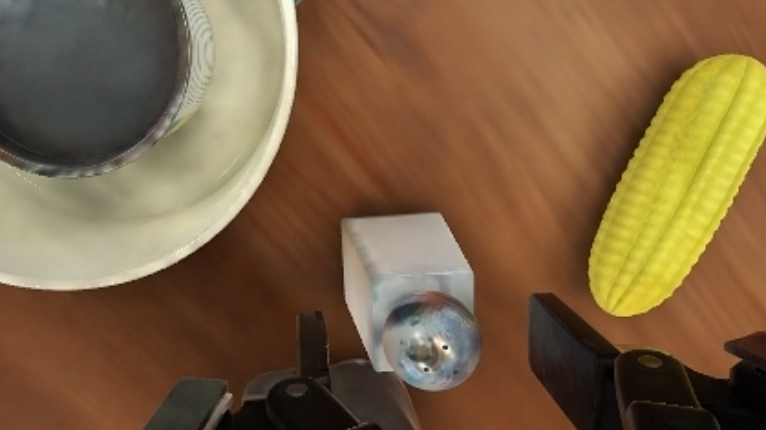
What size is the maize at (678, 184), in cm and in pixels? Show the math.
True size ≈ 9.1 cm
Edge pixels: (610, 312), (748, 56)
Apparent size = √((748 − 610)² + (312 − 56)²) = 291 px
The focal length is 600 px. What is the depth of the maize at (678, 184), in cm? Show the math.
Distance from the camera = focal length × true size ÷ apparent size = 600 × 9.1 ÷ 291 = 18.8 cm
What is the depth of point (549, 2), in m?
0.203
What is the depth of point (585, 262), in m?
0.225
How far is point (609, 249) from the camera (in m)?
0.201
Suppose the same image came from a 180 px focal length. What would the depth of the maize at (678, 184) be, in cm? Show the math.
Distance from the camera = focal length × true size ÷ apparent size = 180 × 9.1 ÷ 291 = 5.6 cm
